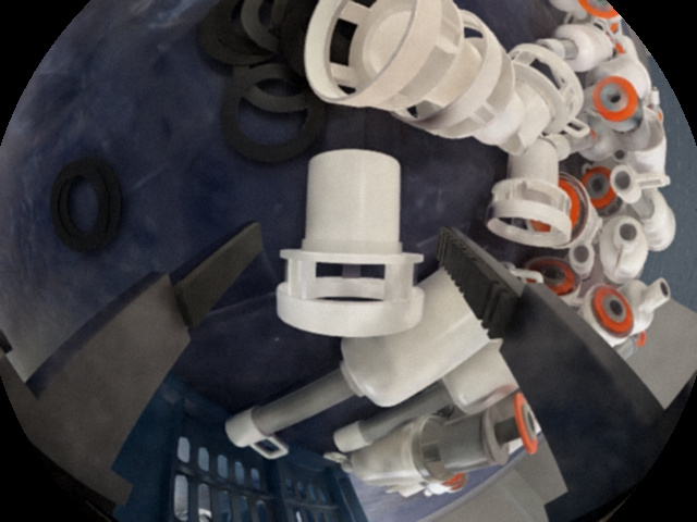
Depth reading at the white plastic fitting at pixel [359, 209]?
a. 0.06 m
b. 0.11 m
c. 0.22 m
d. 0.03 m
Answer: b
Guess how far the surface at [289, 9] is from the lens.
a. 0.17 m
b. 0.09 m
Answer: b
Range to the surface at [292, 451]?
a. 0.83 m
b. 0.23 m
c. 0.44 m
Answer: b
